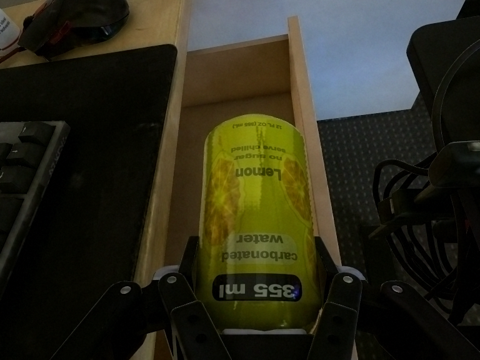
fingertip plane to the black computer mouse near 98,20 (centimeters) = 16.3
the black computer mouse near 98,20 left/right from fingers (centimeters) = 15.0 to the left
